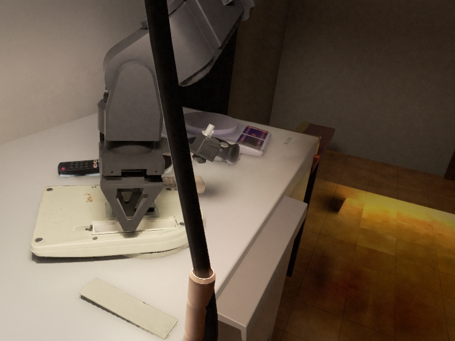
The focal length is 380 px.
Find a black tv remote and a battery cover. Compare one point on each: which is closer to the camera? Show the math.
Black tv remote: pixel (63, 168), depth ≈ 68.7 cm
Battery cover: pixel (108, 292), depth ≈ 42.6 cm
Depths: 42.6 < 68.7
Closer: battery cover
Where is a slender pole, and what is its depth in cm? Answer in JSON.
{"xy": [198, 303], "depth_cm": 9.3}
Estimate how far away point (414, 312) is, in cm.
165.0
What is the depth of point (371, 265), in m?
1.93
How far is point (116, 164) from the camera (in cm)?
38.6
